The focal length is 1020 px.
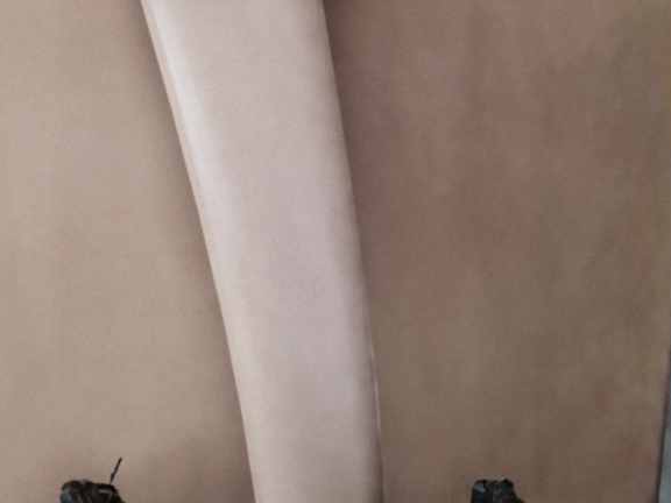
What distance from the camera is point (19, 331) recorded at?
96mm

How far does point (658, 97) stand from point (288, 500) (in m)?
0.075

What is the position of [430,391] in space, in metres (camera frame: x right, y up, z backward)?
(0.012, -0.017, -0.125)

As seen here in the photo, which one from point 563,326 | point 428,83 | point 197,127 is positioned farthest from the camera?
point 563,326

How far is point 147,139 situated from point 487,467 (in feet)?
0.218

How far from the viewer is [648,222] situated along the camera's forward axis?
13.6cm

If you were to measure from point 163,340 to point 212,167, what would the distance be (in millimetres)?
30

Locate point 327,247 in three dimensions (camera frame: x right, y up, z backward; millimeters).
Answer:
(-1, 0, -84)

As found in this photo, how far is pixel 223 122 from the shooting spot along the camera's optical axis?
80 mm

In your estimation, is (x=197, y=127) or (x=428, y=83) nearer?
(x=197, y=127)

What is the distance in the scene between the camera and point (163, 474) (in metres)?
0.109

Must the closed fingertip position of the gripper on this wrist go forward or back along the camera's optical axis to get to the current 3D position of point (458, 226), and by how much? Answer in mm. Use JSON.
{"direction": "forward", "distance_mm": 21}

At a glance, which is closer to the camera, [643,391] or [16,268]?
[16,268]

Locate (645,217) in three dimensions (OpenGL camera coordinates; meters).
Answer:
(0.041, 0.005, -0.135)

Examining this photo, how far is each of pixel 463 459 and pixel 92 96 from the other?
0.069 metres

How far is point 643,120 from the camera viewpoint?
12.9cm

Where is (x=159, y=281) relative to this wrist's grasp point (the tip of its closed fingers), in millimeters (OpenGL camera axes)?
(-14, 25, -3)

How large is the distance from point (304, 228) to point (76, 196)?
0.082ft

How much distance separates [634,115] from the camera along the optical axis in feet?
0.421

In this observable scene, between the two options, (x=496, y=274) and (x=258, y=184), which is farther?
(x=496, y=274)

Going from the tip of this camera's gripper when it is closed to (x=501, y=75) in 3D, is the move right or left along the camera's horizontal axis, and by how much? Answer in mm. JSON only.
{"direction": "right", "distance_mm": 23}

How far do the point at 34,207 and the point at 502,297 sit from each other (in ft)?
0.196

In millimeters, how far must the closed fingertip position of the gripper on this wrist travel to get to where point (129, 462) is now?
20

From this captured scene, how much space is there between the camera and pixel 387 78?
0.355ft

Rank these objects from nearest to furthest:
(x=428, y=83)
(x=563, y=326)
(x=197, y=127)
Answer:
(x=197, y=127) → (x=428, y=83) → (x=563, y=326)

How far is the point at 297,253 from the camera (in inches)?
3.26

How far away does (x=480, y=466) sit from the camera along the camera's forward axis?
5.27 inches
